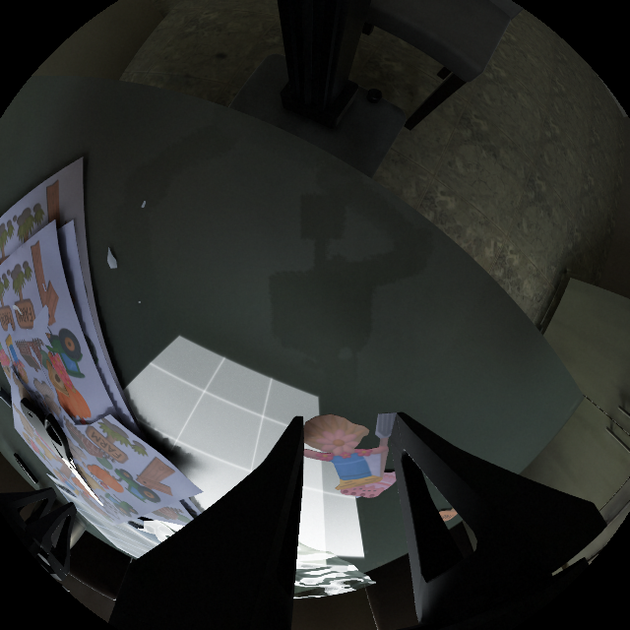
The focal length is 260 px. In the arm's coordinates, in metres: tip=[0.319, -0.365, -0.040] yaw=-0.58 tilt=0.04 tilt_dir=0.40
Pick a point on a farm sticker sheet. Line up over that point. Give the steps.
Farm sticker sheet: at (135, 468)
Where the gripper would land: (339, 374)
Offset right in the picture: about -0.159 m
Offset up in the picture: about -0.095 m
Picture right, in the arm's axes = (cos(yaw), sin(yaw)) = (cos(-0.58), sin(-0.58)) = (0.836, -0.548)
Picture up, in the arm's axes = (-sin(yaw), cos(yaw)) = (0.548, 0.836)
Move = offset right * picture right + offset up * picture up = -0.159 * (0.836, -0.548) + (-0.095) * (0.548, 0.836) = (-0.185, 0.008) m
Goal = tip + move = (0.319, -0.365) + (-0.185, 0.008) = (0.134, -0.357) m
Length of the move = sqrt((-0.185)^2 + 0.008^2) = 0.185 m
Lined up to begin with (within 0.02 m)? 0.185 >= 0.02, so no
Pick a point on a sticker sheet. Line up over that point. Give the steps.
Sticker sheet: at (90, 391)
Where the gripper would land: (339, 374)
Offset right in the picture: about -0.165 m
Offset up in the picture: about -0.018 m
Picture right, in the arm's axes = (cos(yaw), sin(yaw)) = (cos(-0.58), sin(-0.58)) = (0.836, -0.548)
Picture up, in the arm's axes = (-sin(yaw), cos(yaw)) = (0.548, 0.836)
Move = offset right * picture right + offset up * picture up = -0.165 * (0.836, -0.548) + (-0.018) * (0.548, 0.836) = (-0.148, 0.075) m
Goal = tip + move = (0.319, -0.365) + (-0.148, 0.075) = (0.171, -0.290) m
Length of the move = sqrt((-0.148)^2 + 0.075^2) = 0.166 m
Lined up to begin with (within 0.02 m)? 0.166 >= 0.02, so no
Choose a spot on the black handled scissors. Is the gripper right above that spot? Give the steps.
Black handled scissors: at (59, 445)
Where the gripper would land: (339, 374)
Offset right in the picture: about -0.259 m
Offset up in the picture: about -0.092 m
Picture right, in the arm's axes = (cos(yaw), sin(yaw)) = (cos(-0.58), sin(-0.58)) = (0.836, -0.548)
Picture up, in the arm's axes = (-sin(yaw), cos(yaw)) = (0.548, 0.836)
Move = offset right * picture right + offset up * picture up = -0.259 * (0.836, -0.548) + (-0.092) * (0.548, 0.836) = (-0.267, 0.065) m
Goal = tip + move = (0.319, -0.365) + (-0.267, 0.065) = (0.052, -0.300) m
Length of the move = sqrt((-0.267)^2 + 0.065^2) = 0.275 m
Lined up (within 0.02 m)? 0.275 >= 0.02, so no
